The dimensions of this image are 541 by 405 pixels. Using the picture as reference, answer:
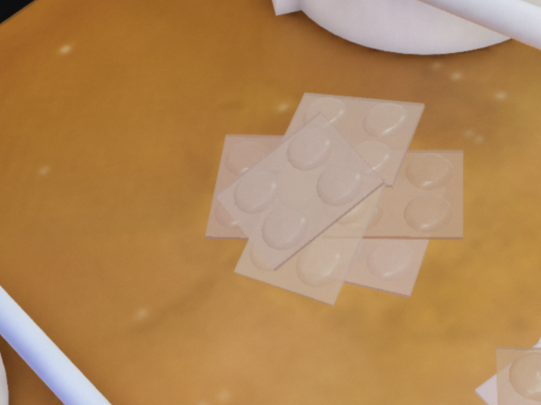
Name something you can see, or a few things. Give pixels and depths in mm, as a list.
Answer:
- translucent plate (300, 171): 278 mm

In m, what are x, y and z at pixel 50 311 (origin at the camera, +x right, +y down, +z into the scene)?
(-0.056, 0.028, 0.278)

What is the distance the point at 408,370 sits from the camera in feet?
0.84

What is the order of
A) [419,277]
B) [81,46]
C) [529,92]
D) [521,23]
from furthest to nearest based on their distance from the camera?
[81,46]
[529,92]
[419,277]
[521,23]

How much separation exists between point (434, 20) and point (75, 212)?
112 mm

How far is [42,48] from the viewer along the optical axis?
13.35 inches

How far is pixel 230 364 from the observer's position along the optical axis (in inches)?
10.31

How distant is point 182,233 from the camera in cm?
28.8

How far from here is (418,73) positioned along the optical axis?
312mm

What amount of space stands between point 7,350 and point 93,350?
2.2 cm

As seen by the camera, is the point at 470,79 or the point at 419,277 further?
the point at 470,79

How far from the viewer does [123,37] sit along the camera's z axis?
33.7 cm

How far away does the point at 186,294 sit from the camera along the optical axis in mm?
276

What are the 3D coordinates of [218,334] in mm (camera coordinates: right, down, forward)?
(-13, 32, 268)

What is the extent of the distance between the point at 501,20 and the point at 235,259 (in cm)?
8.9

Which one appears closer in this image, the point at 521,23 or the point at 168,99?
the point at 521,23

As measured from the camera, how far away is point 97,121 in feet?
1.04
